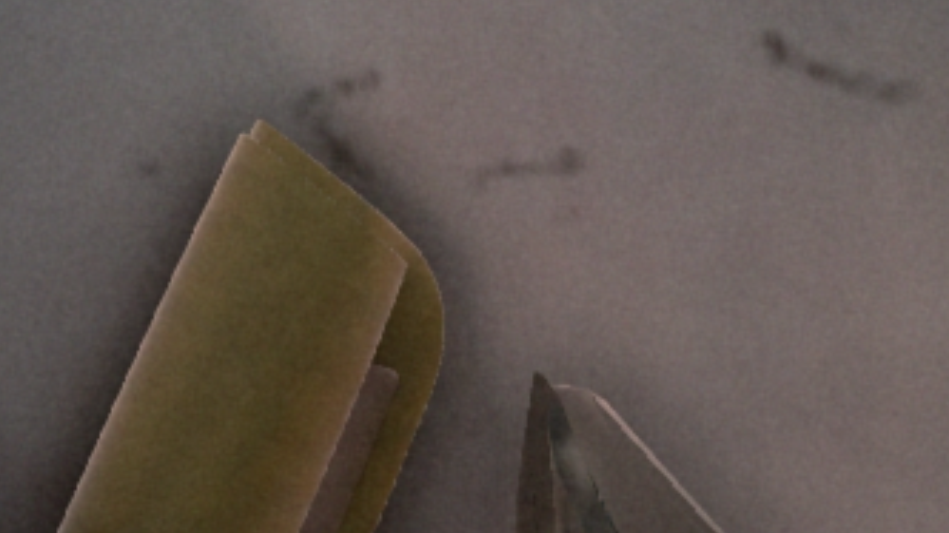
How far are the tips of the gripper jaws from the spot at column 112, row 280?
1.8 centimeters
